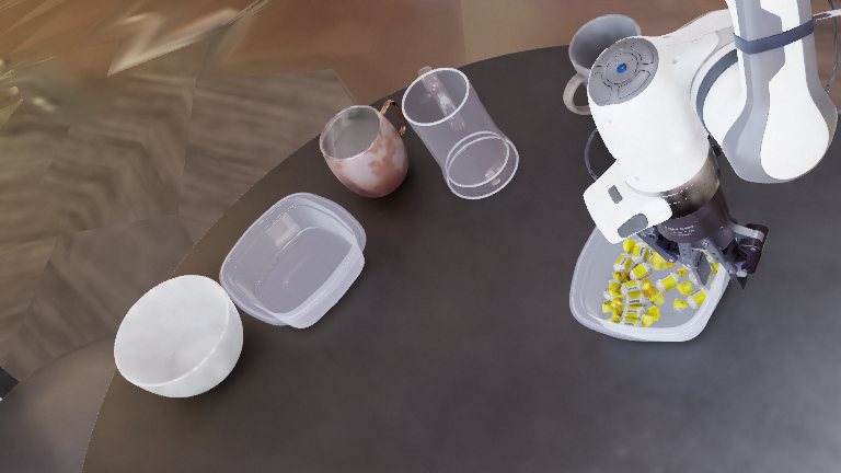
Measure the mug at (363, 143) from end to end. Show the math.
Physical span ≈ 11.8 cm
Endpoints: (357, 105), (372, 196)
Apparent span = √((372 - 357)² + (196 - 105)²) = 92 px
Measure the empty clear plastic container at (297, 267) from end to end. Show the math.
Physical span ≈ 17.6 cm
Endpoints: (245, 311), (347, 210)
Apparent span = √((347 - 245)² + (311 - 210)²) = 144 px
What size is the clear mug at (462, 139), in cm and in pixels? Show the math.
Physical span ≈ 17.1 cm
Endpoints: (419, 77), (498, 190)
Apparent span = √((498 - 419)² + (190 - 77)²) = 138 px
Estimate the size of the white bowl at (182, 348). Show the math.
Physical span ≈ 15.6 cm
Endpoints: (135, 384), (226, 294)
Apparent span = √((226 - 135)² + (384 - 294)²) = 128 px
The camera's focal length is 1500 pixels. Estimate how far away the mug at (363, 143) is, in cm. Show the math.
Depth = focal length × physical span / apparent span = 1500 × 11.8 / 92 = 192.4 cm
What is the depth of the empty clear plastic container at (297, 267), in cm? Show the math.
Depth = focal length × physical span / apparent span = 1500 × 17.6 / 144 = 183.3 cm
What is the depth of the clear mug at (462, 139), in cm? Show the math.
Depth = focal length × physical span / apparent span = 1500 × 17.1 / 138 = 185.9 cm
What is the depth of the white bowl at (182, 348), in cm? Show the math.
Depth = focal length × physical span / apparent span = 1500 × 15.6 / 128 = 182.8 cm
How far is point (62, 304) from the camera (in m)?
3.19
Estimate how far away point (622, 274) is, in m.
1.68
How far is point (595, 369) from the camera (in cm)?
164.8
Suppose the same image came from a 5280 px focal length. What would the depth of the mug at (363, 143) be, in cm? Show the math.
Depth = focal length × physical span / apparent span = 5280 × 11.8 / 92 = 677.2 cm
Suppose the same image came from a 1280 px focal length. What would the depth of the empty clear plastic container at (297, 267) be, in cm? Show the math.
Depth = focal length × physical span / apparent span = 1280 × 17.6 / 144 = 156.4 cm
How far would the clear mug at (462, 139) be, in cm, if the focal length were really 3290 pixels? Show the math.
Depth = focal length × physical span / apparent span = 3290 × 17.1 / 138 = 407.7 cm
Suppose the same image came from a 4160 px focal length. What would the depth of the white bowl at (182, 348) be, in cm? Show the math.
Depth = focal length × physical span / apparent span = 4160 × 15.6 / 128 = 507.0 cm
